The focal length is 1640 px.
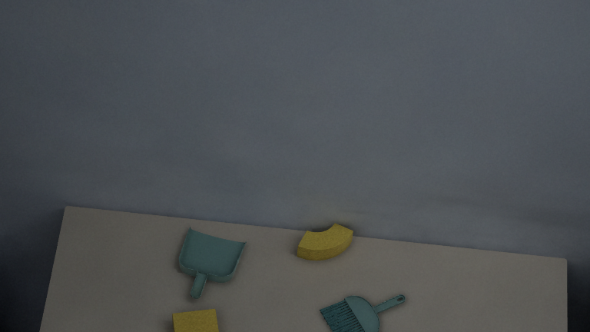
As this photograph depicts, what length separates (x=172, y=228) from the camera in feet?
12.812

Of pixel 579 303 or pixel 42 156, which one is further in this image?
pixel 579 303

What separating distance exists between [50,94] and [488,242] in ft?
3.600

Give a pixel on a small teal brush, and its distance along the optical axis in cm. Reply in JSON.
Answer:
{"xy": [364, 313], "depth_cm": 379.0}

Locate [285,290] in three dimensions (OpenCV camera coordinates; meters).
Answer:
(-0.022, 0.292, 3.824)

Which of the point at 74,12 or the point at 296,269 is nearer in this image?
the point at 74,12

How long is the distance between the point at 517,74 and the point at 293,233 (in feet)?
2.626

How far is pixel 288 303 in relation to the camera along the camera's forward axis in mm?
3806

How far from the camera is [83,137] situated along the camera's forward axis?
3689mm

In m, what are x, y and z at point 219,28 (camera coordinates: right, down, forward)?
(-0.154, -0.279, 3.330)

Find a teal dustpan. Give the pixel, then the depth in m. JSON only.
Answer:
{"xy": [199, 252], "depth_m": 3.870}

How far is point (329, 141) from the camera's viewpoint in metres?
3.614

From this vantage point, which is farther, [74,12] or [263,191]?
[263,191]

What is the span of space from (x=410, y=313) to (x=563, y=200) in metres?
0.439

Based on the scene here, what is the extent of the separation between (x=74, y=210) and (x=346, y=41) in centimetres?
94.0

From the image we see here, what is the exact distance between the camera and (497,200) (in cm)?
374.3

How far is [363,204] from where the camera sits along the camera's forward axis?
12.498 ft

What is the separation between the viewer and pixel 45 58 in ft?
11.367

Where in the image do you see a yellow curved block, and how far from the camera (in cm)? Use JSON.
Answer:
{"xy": [320, 243], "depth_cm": 384.6}

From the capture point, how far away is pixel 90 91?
3544 millimetres
